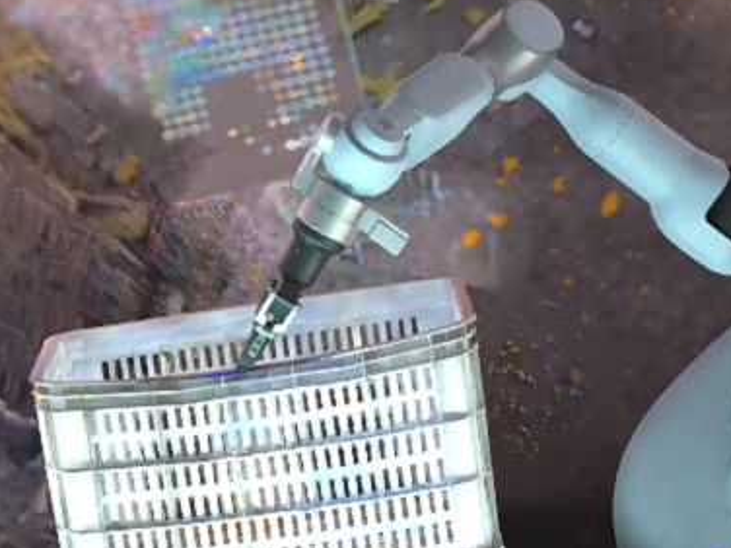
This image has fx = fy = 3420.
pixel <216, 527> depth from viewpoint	4.00 meters
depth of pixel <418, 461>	4.00 meters
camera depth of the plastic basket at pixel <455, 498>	4.01 meters
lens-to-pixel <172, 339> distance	4.30 meters
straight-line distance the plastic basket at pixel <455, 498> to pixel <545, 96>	0.55 meters
